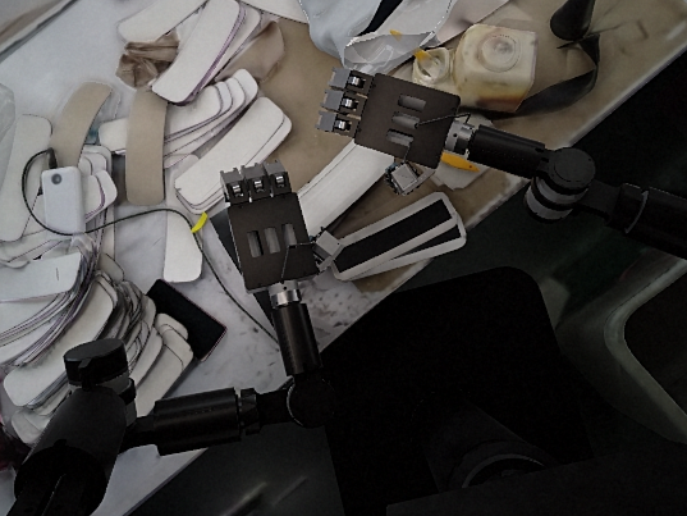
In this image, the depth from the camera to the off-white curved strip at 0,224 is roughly 103.0 centimetres.
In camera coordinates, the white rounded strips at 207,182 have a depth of 103.3 centimetres.
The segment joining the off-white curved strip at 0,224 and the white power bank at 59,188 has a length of 14.4 centimetres.
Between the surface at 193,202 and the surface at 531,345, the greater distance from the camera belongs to the surface at 531,345.
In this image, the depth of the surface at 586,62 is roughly 103.2 centimetres.
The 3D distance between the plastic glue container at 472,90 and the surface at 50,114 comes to 82.9 centimetres.
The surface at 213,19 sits 107.9 centimetres from the camera.
